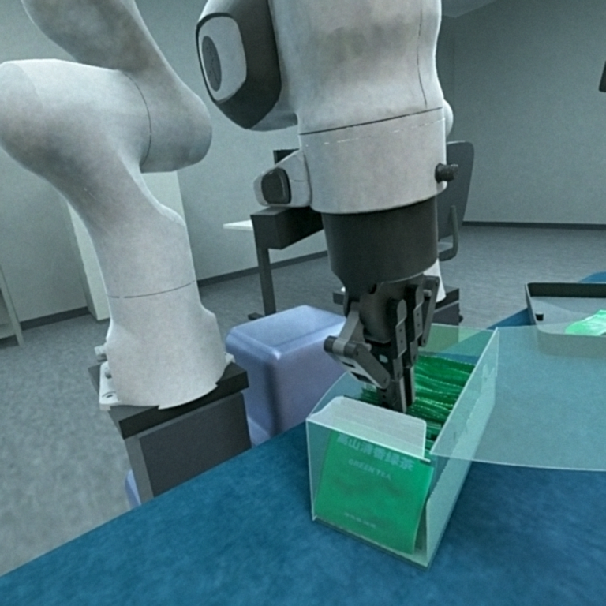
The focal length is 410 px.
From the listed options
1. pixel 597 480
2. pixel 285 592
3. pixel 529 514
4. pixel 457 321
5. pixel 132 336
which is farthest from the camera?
pixel 457 321

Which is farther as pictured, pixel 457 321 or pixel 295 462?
pixel 457 321

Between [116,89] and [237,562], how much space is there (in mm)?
448

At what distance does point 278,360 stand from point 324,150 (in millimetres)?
449

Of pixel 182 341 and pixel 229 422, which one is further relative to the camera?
pixel 229 422

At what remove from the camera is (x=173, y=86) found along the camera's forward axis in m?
0.47

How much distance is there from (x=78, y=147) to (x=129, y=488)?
0.80 meters

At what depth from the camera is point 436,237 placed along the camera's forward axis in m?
0.26

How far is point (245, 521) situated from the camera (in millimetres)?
342

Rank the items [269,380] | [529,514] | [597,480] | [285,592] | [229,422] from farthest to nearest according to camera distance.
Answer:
[269,380] > [229,422] > [597,480] > [529,514] > [285,592]

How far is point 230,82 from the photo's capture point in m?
0.26

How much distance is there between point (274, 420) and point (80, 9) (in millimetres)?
583

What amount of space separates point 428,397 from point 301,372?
0.28 meters

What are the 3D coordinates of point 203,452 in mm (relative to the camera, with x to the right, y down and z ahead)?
(-130, 197, 536)

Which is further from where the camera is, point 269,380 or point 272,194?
point 269,380

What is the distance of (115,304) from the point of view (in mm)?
486

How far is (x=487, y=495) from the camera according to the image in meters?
0.34

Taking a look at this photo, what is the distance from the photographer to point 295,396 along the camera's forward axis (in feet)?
2.18

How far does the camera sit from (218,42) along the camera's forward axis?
253 millimetres

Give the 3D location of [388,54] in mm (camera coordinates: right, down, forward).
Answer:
(42, -123, 202)

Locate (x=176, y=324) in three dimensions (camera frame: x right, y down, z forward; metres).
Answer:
(-0.155, 0.026, 0.497)

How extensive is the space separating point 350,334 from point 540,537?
213mm

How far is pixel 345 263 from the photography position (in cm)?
26.2
